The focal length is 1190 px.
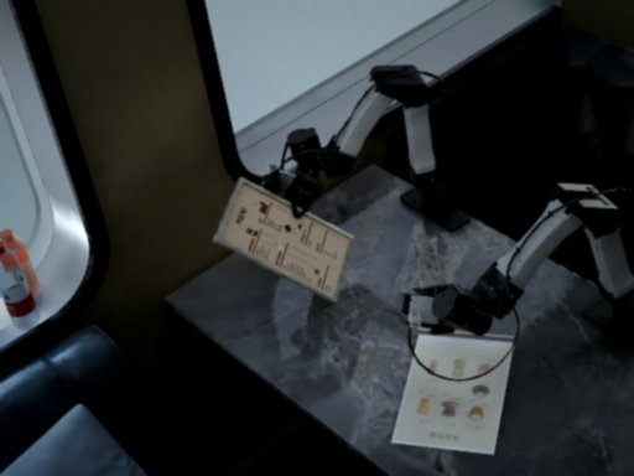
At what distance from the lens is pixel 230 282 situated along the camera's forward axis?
114.10 inches

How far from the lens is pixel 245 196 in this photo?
8.785 feet

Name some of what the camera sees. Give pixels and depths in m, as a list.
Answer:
- menu stand (265,218): 2.662 m
- clear water bottle (14,296): 2.607 m

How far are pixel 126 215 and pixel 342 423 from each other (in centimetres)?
68.8

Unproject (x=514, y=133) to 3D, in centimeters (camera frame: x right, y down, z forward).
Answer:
(55.0, -29.1, 330.3)

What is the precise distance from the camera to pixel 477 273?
280.1 centimetres

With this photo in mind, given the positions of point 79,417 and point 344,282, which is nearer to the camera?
point 79,417

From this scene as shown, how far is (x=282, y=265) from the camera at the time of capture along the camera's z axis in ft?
8.51

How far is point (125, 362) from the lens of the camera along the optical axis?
105.84 inches

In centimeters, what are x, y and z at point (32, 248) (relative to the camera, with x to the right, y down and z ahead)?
(-68.3, 2.5, 285.1)

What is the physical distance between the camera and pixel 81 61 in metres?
2.44

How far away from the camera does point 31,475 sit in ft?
8.25

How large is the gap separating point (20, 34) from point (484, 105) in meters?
1.37

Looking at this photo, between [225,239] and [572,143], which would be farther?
[572,143]

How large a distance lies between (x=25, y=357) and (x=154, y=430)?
0.36 m

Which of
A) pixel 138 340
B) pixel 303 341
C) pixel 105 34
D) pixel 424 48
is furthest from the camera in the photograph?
pixel 424 48

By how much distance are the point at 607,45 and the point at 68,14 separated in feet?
5.41

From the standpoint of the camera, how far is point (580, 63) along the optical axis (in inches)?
131.90
